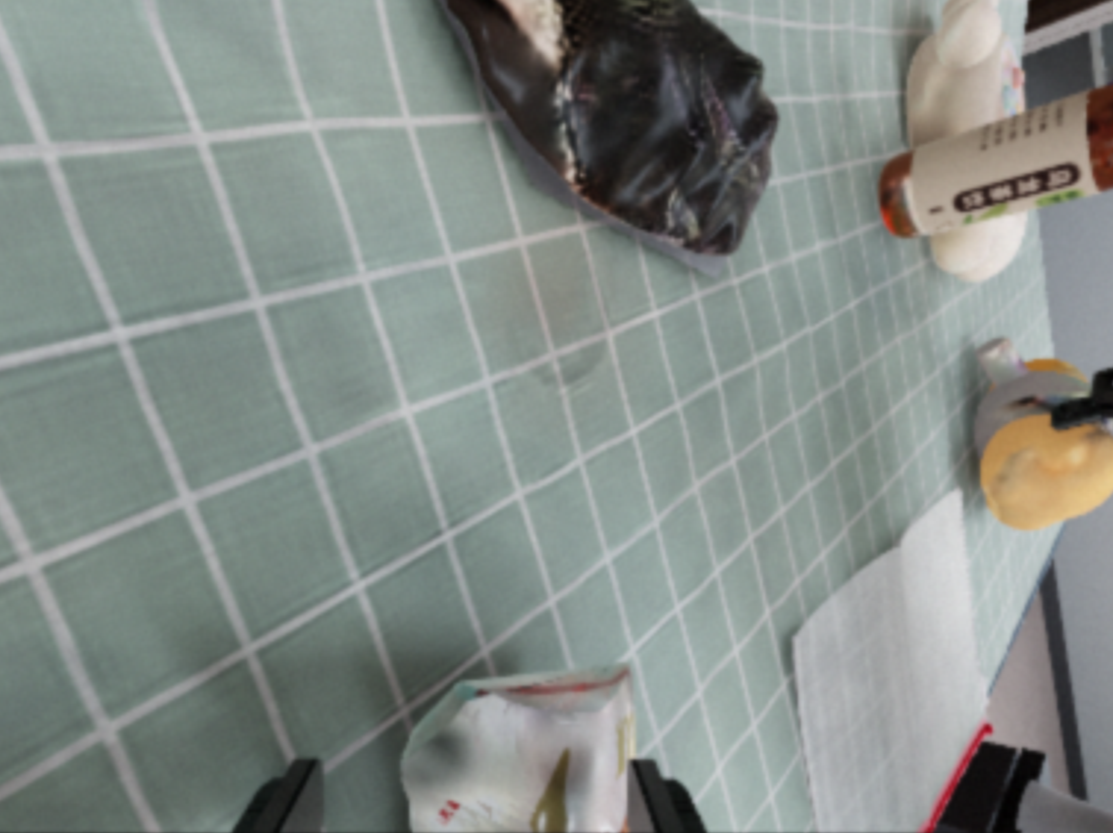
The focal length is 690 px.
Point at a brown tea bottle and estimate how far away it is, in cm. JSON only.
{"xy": [1029, 142], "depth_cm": 45.4}
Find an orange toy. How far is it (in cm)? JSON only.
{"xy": [1064, 472], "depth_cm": 58.3}
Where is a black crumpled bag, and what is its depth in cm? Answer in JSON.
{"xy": [655, 113], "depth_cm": 29.3}
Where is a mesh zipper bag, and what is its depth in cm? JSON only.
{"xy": [878, 631], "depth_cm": 50.2}
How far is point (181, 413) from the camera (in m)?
0.192
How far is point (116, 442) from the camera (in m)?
0.181
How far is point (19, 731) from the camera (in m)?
0.166
